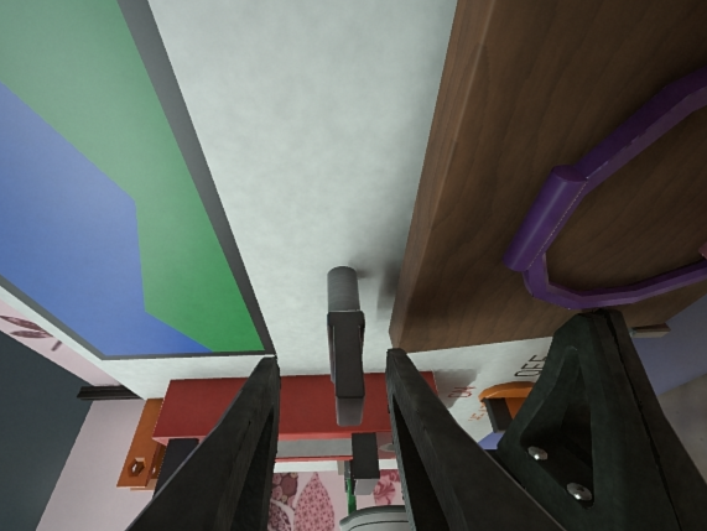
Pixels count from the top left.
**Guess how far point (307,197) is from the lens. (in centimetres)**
9.6 cm.

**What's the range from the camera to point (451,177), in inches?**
2.7 in.

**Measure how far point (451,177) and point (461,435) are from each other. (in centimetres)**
5.3 cm.

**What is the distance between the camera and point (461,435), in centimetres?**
6.5 cm.

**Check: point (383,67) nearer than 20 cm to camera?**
Yes.

